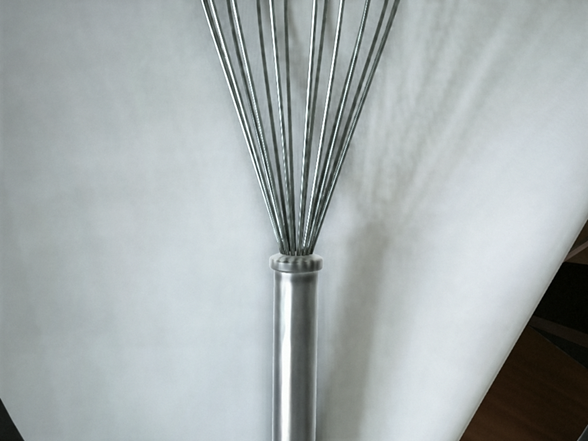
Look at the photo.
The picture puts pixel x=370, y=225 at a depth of twenty-four centimetres.
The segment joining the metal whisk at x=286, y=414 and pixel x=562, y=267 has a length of seventy-three centimetres.
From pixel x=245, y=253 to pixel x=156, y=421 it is seven centimetres.
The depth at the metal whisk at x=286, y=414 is twenty-one centimetres.
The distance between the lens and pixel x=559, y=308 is seventy-eight centimetres.
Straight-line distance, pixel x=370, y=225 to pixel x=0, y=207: fourteen centimetres.
